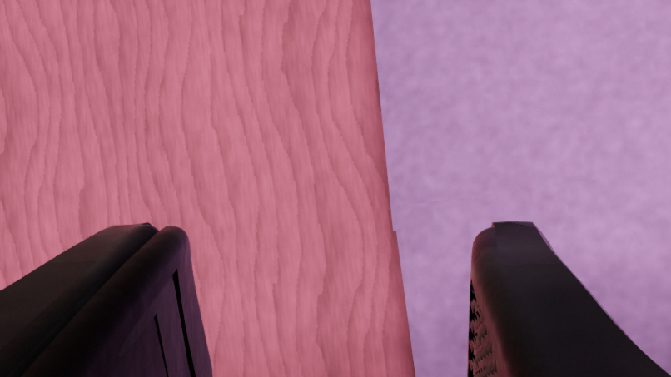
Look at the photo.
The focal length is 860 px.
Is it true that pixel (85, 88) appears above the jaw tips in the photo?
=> Yes.
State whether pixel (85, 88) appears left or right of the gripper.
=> For pixel (85, 88), it's left.
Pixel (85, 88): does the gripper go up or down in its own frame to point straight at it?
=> The gripper should go down.
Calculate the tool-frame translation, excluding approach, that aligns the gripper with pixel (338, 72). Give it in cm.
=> Move 1.0cm to the left and 1.7cm down.
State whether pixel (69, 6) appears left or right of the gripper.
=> For pixel (69, 6), it's left.
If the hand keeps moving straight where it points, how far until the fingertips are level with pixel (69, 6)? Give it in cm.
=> 14.2cm or so.
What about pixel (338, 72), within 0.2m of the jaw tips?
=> yes
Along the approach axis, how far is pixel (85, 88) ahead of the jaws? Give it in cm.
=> That'd be 13.0cm.
